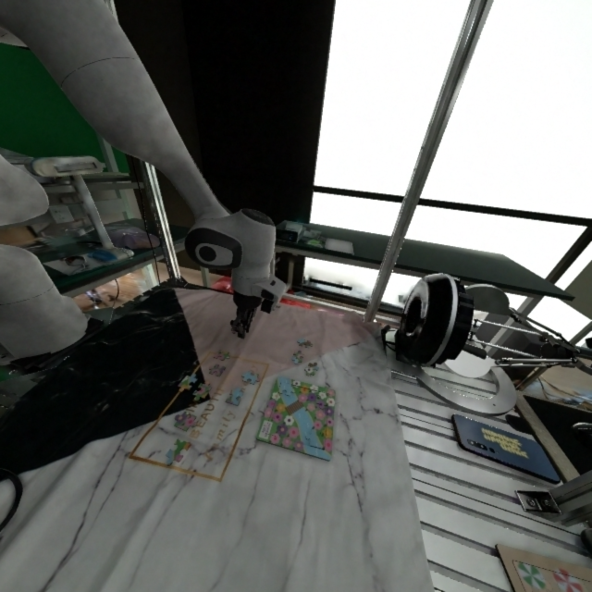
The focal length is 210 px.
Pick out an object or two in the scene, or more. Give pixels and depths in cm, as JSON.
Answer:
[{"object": "black ring", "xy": [447, 315], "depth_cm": 45.7}, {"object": "flower puzzle board", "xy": [308, 413], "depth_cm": 46.1}]

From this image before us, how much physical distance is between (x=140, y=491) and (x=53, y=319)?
44.4 cm

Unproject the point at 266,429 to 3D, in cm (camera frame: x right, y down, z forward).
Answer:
(-5.9, 27.1, 42.2)

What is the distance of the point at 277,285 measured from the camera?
19.77 inches

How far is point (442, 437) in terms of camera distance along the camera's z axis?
18.04 inches

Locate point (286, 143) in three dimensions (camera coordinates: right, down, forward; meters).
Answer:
(-0.076, -1.191, 1.631)

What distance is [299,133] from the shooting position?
1577 millimetres

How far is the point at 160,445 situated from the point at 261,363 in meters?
0.255

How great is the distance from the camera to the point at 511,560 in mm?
305

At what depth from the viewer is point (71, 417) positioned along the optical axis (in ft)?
1.357

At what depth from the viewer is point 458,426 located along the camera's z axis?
0.456 m

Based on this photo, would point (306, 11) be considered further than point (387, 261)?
Yes

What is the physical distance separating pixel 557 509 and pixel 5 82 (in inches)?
90.14

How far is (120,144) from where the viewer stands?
31.0 centimetres

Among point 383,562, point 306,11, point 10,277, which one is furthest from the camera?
point 306,11

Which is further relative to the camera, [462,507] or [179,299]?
[179,299]

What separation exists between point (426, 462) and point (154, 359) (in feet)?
2.165

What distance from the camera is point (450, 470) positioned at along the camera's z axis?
0.397m
